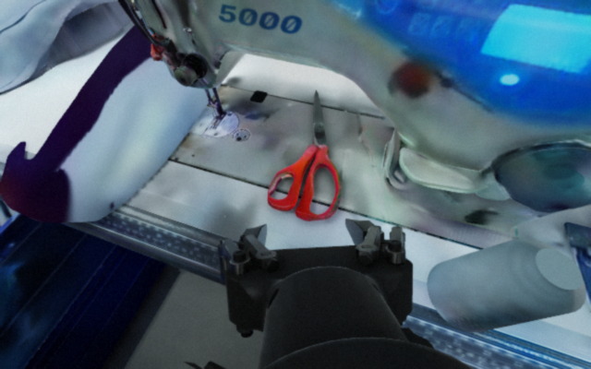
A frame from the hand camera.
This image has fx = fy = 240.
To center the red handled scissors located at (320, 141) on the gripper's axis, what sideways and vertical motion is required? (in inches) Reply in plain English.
The sideways and vertical offset from the gripper's axis to the red handled scissors located at (320, 141) is 1.1 inches right and 3.4 inches up.
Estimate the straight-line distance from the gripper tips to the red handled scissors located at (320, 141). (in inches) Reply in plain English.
The gap between the jaw tips and the red handled scissors located at (320, 141) is about 5.8 inches.
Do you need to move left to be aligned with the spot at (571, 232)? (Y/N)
N
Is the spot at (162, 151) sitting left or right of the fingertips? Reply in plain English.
The spot at (162, 151) lies to the gripper's left.
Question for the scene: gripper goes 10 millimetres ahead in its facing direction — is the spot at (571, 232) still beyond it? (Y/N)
Y
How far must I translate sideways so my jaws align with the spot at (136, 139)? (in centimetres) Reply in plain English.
The TCP must translate sideways to align with the spot at (136, 139), by 24.6 centimetres left.
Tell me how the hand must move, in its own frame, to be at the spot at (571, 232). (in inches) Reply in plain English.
The fingertips will meet the spot at (571, 232) after a gripper-frame move of 11.8 inches right, 0.8 inches down and 1.1 inches forward.
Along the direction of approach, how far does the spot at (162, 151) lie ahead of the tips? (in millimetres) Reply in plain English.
For the fingertips to be even with the spot at (162, 151), the arm must advance 121 millimetres.
